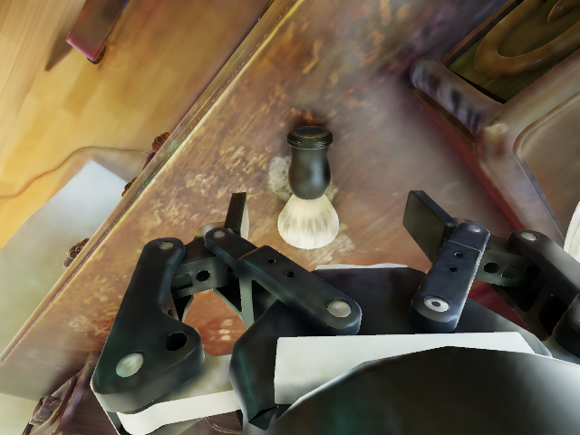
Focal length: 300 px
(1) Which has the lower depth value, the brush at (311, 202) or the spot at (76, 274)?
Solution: the brush at (311, 202)
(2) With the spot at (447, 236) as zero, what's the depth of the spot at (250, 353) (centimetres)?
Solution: around -5.7 cm
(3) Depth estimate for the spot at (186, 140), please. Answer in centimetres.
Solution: around 25.3 cm
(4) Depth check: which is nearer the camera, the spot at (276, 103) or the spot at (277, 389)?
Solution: the spot at (277, 389)
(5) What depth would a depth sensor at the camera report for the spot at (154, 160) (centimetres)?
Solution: around 27.0 cm
